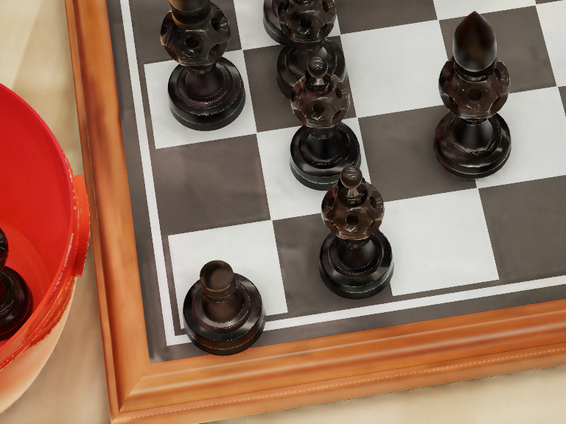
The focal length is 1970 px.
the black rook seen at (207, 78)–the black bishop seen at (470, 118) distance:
107 mm
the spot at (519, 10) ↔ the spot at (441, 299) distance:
134 mm
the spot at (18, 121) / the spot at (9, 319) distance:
77 mm
